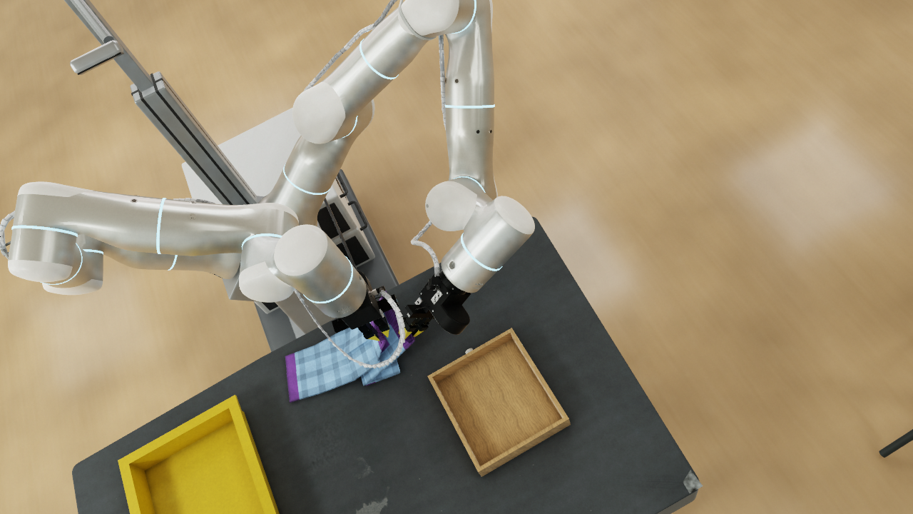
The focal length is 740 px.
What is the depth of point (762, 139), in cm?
262.7
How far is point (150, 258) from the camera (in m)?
1.724
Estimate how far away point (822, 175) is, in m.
2.505
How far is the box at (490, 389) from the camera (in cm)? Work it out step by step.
Real span ~ 25.2 cm
Opposite edges: (467, 349), (526, 450)
Span in pixels = sqrt((526 - 467)**2 + (450 - 349)**2) = 117 px
Distance from the camera = focal length * real span / span in pixels = 740 * 25.2 / 117 = 159.4 cm
